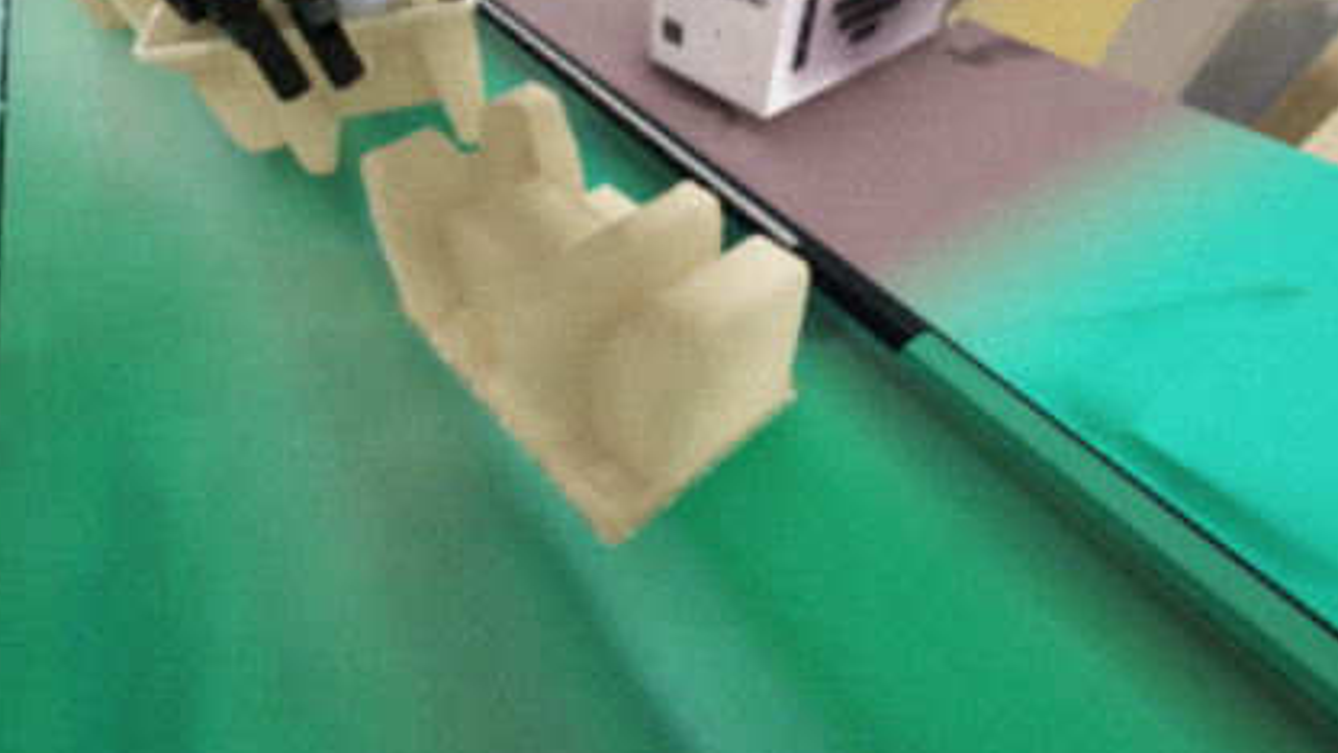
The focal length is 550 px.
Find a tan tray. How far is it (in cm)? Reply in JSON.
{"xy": [648, 397], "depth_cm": 21.9}
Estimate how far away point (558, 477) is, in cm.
28.1
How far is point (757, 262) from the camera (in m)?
0.232
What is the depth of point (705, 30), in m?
0.441
